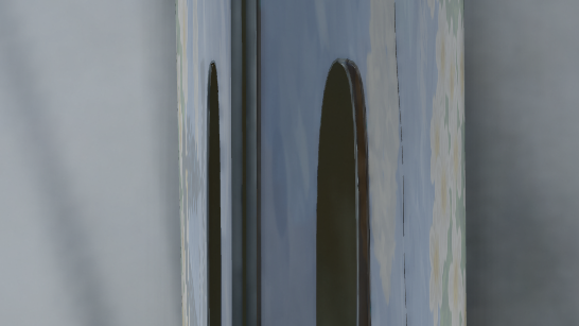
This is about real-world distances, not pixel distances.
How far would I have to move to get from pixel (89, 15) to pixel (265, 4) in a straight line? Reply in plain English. 16.0 centimeters or so.
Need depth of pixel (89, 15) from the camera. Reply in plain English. The depth is 22.4 centimeters.
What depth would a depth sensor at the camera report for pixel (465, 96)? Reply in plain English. About 22.4 centimeters from the camera.
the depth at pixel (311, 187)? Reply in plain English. Depth: 8.2 centimeters.
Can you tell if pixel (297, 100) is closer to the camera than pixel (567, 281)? Yes.
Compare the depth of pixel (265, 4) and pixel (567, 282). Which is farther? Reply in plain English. Pixel (567, 282), it's more distant.
